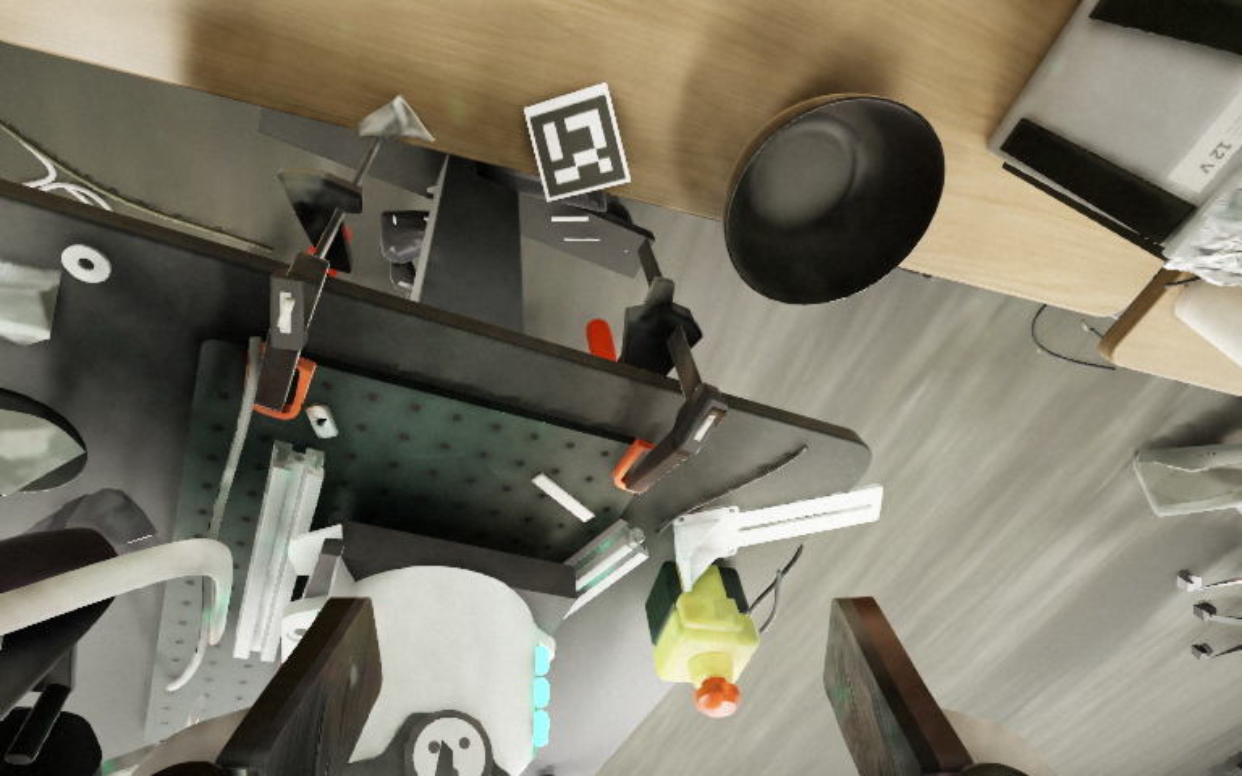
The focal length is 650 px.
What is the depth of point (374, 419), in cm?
39.7
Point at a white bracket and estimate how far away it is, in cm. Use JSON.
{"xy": [694, 539], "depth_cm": 49.6}
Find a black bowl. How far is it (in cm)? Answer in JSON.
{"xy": [830, 188], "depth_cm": 56.0}
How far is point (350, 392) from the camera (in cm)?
38.2
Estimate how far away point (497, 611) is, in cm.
41.8
